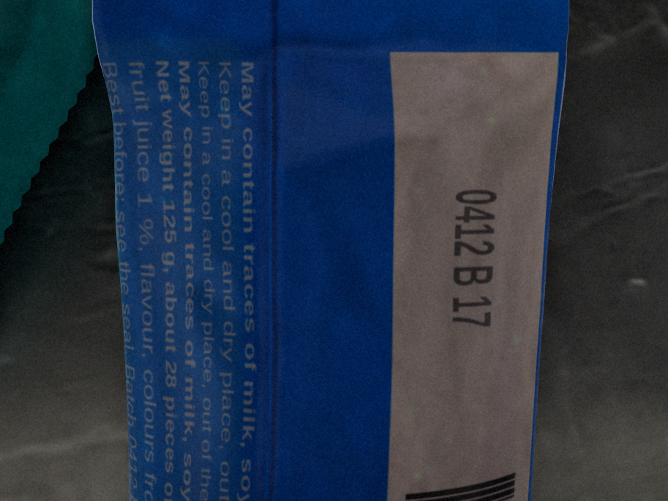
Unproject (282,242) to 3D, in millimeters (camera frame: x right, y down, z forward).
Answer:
(-6, -1, 79)

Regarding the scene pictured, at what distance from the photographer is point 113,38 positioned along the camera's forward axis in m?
0.084

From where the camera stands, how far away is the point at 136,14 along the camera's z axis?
0.083 meters

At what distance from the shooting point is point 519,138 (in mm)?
83

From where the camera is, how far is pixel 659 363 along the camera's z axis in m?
0.141

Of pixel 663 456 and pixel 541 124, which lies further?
pixel 663 456

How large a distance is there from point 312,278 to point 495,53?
0.035 meters

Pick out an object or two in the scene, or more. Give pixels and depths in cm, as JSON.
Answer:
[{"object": "blue snack packet", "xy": [380, 203], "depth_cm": 8.0}]

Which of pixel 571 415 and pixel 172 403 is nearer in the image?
pixel 172 403

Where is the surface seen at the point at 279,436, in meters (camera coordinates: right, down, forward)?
(-0.006, 0.020, 0.079)

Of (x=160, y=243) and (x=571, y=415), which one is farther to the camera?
(x=571, y=415)

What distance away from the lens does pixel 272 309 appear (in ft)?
0.261

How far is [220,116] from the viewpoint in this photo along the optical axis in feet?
0.275

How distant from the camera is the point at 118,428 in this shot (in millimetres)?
142

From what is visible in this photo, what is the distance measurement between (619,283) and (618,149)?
0.026 meters

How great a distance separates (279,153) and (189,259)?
16 millimetres

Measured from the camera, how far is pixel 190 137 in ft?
0.276

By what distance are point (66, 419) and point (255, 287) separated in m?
0.080
